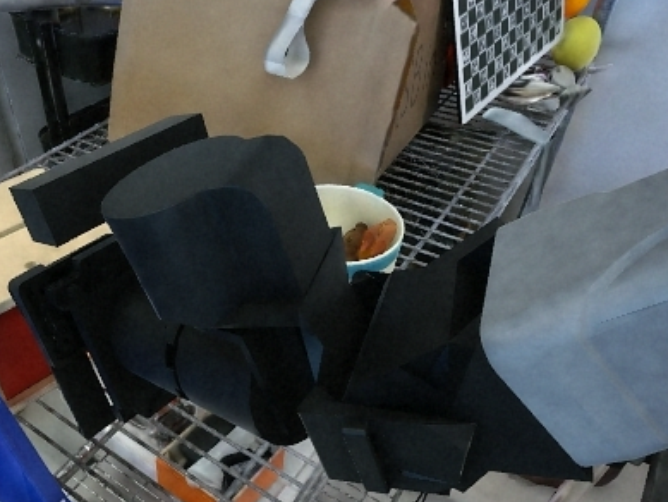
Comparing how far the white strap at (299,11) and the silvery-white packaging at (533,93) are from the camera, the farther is the silvery-white packaging.
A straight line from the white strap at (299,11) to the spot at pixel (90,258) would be 0.423 m long.
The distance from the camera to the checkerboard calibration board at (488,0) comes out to 0.793 m.
